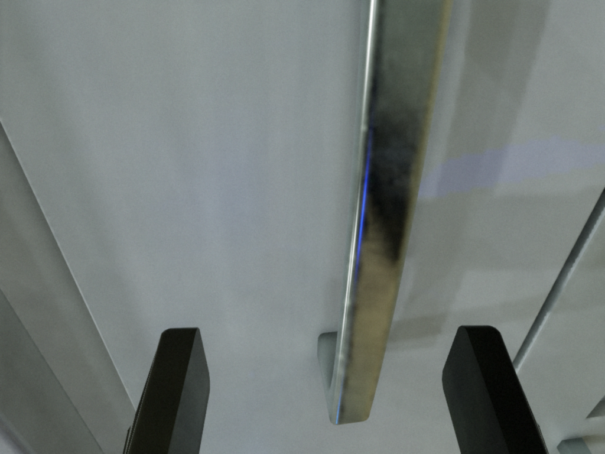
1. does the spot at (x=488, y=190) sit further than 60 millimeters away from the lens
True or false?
true
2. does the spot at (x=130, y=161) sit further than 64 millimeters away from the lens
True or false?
true
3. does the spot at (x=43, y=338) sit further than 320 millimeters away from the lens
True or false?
false
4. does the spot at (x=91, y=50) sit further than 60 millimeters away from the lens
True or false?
true
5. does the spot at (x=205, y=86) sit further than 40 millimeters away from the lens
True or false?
true
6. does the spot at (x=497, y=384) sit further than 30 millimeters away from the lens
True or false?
true
